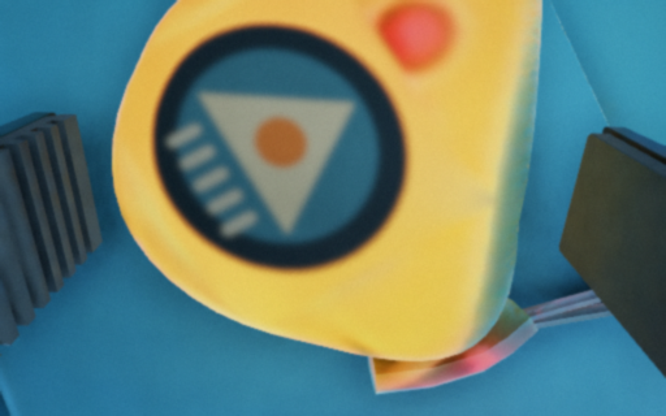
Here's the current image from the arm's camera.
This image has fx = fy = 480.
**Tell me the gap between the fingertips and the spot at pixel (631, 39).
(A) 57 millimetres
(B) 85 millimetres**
(B) 85 millimetres

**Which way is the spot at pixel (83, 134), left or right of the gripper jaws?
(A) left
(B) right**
(A) left

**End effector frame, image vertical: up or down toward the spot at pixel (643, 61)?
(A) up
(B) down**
(A) up

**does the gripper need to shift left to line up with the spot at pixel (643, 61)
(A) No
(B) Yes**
(A) No

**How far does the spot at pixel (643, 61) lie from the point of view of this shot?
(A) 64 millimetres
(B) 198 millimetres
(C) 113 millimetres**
(C) 113 millimetres

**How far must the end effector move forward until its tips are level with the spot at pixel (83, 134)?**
20 millimetres

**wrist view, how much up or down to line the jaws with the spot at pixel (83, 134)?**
Up 4 millimetres

